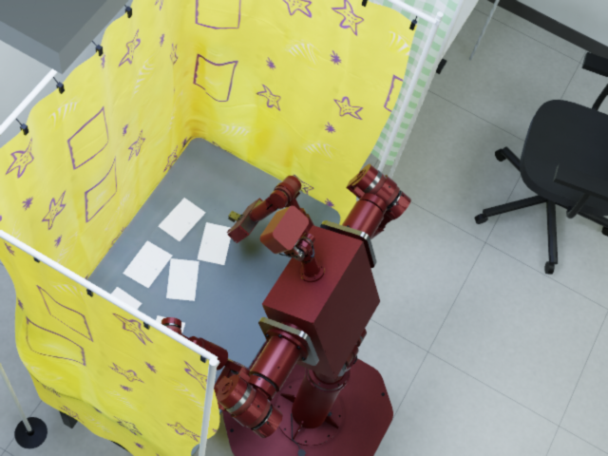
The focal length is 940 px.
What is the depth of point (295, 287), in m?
2.514
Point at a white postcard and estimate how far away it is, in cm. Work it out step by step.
Pixel: (218, 249)
Edges: (201, 240), (228, 246)
Apparent span = sqrt((228 - 201)^2 + (246 - 240)^2) = 28 px
Real span ≈ 9.4 cm
Distance = focal length * real span / apparent span = 940 * 9.4 / 28 = 315.6 cm
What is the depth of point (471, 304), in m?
3.991
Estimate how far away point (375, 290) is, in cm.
273.2
